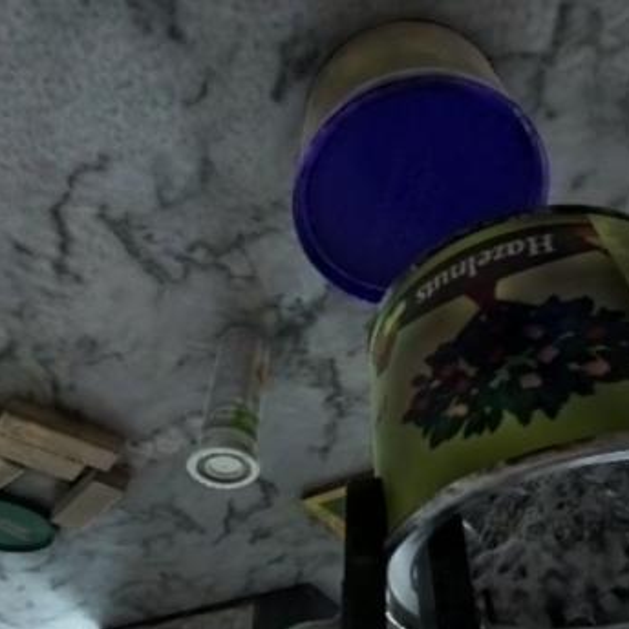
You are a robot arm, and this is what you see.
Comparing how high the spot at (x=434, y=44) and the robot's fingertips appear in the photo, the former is higher.
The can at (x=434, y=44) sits 0.153 metres from the gripper's fingertips.
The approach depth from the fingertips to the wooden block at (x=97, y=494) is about 0.158 metres.
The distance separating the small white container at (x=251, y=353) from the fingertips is 0.200 metres.
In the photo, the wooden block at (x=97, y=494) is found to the left of the gripper.
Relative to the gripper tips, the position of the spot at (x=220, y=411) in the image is higher.
